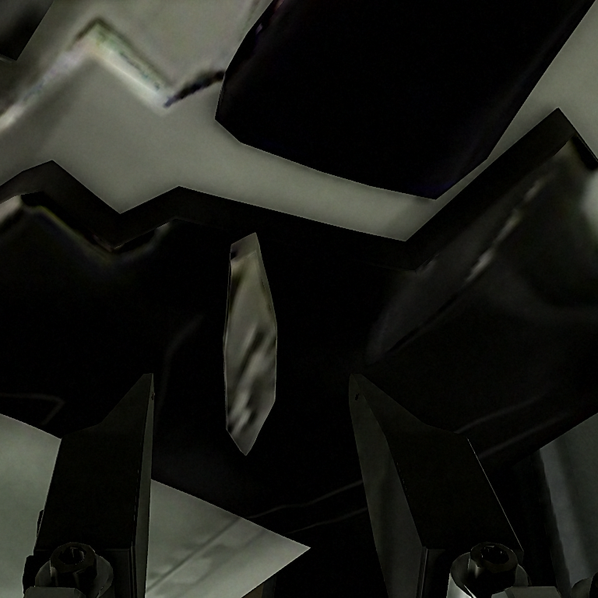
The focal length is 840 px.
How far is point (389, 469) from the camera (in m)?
0.124
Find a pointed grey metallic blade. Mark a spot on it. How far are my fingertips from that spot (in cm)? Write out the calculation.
Where the fingertips would meet: at (254, 384), depth ~ 16.3 cm
Pointed grey metallic blade: at (240, 332), depth ~ 17.7 cm
Ahead = object depth - fingertip depth = 17.7 - 16.3 = 1.4 cm
Right of the fingertips ~ -0.2 cm
Down from the fingertips ~ -0.9 cm
Straight-line distance = sqrt(ahead**2 + right**2 + down**2) = sqrt(1.4**2 + (-0.2)**2 + (-0.9)**2) = 1.7 cm
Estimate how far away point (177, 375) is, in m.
0.195
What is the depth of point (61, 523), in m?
0.109
